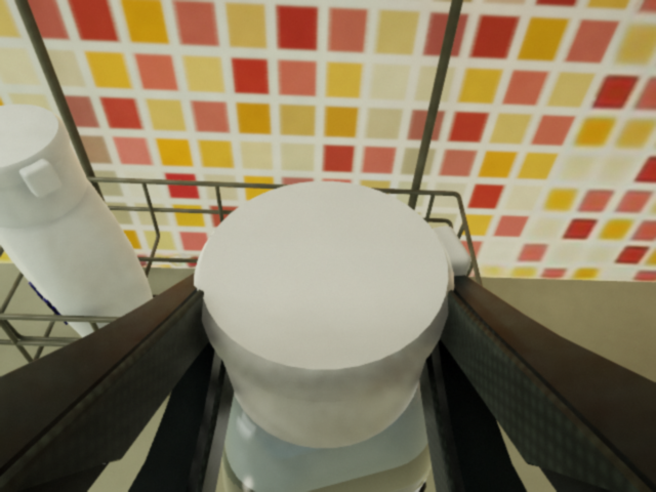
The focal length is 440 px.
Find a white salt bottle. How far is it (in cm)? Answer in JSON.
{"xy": [88, 271], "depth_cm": 20.3}
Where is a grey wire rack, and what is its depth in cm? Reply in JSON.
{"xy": [32, 31], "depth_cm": 21.3}
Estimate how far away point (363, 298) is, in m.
0.070
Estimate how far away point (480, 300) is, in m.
0.068
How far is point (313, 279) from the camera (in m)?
0.073
